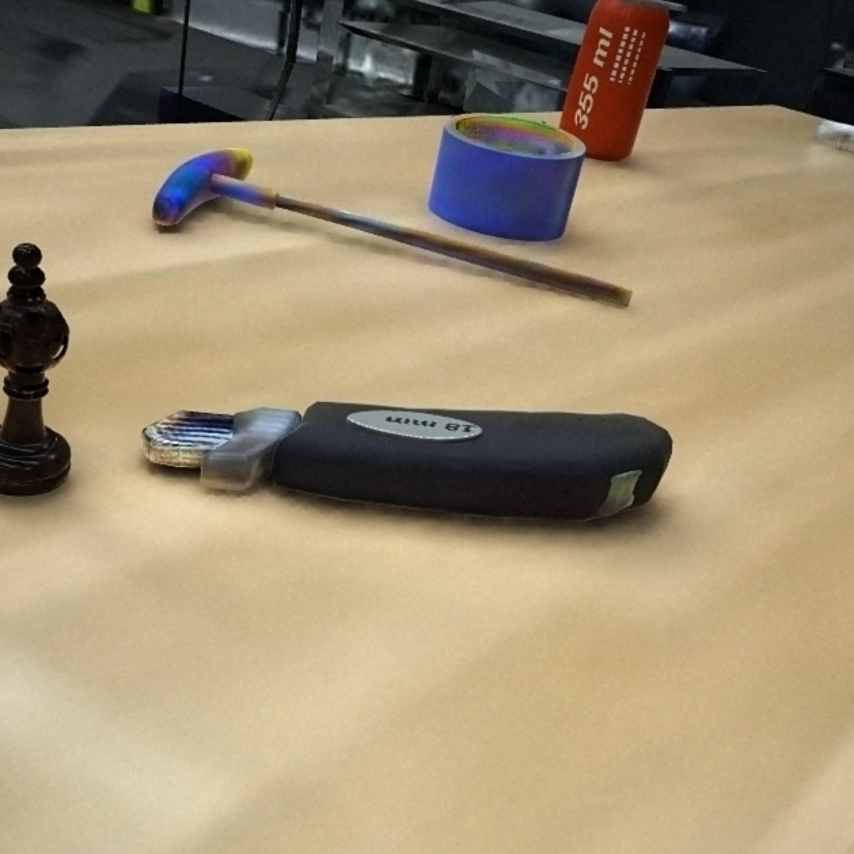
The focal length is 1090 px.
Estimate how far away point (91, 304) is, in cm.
44.2
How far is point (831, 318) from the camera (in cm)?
61.2
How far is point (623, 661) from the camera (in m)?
0.291
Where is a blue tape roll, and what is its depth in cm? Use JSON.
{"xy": [492, 175], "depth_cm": 62.2}
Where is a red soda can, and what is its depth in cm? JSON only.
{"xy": [617, 99], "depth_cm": 87.0}
